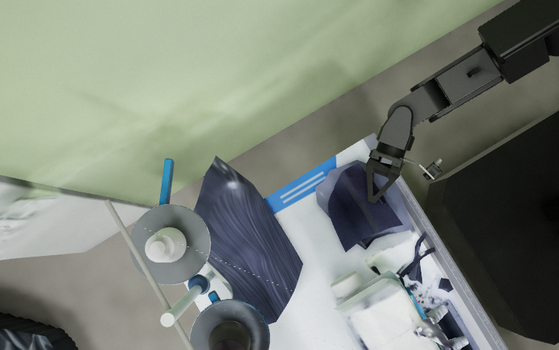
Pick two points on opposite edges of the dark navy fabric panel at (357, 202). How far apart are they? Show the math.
Actual size ≈ 15.1 cm
Endpoints: (342, 171), (372, 234)
Size in pixels = sqrt((372 - 342)^2 + (234 - 171)^2) = 70 px
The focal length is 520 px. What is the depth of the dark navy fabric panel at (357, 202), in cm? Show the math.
Distance from the camera = focal length * actual size / size in pixels = 520 * 15.1 / 70 = 112.2 cm
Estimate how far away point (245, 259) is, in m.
1.000
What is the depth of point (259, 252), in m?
1.013
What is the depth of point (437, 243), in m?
1.136
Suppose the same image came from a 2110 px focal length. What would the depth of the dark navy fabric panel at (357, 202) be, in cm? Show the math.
Distance from the camera = focal length * actual size / size in pixels = 2110 * 15.1 / 70 = 455.2 cm
